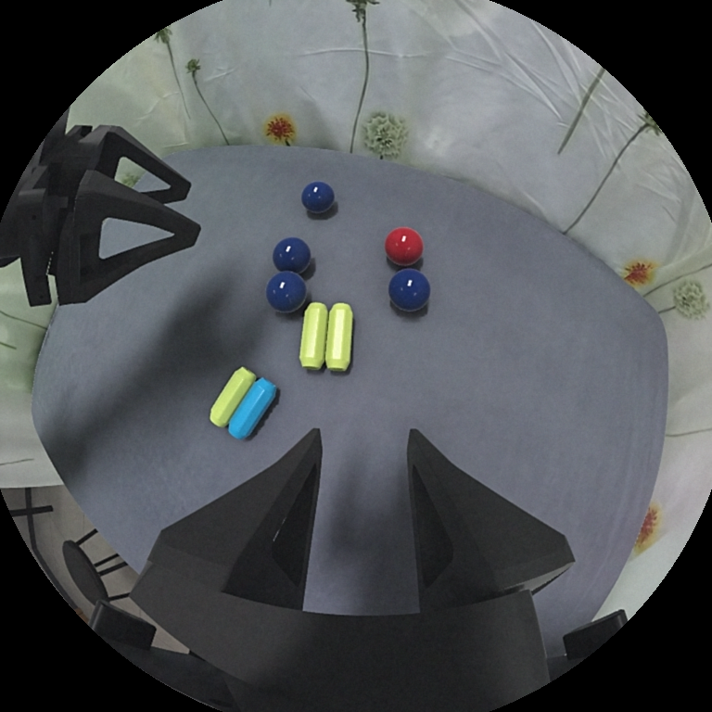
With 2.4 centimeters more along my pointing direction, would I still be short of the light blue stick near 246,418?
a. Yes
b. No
a
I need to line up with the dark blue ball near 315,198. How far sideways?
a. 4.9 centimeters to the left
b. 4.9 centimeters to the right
a
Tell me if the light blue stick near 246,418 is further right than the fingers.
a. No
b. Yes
a
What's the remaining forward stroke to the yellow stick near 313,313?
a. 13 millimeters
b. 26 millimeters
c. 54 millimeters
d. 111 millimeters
d
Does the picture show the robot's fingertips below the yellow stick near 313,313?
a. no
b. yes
b
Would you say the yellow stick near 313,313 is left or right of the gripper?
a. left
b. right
a
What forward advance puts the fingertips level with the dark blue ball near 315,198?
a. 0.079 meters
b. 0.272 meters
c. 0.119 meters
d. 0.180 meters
d
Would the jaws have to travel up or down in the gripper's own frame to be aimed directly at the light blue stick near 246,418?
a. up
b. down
b
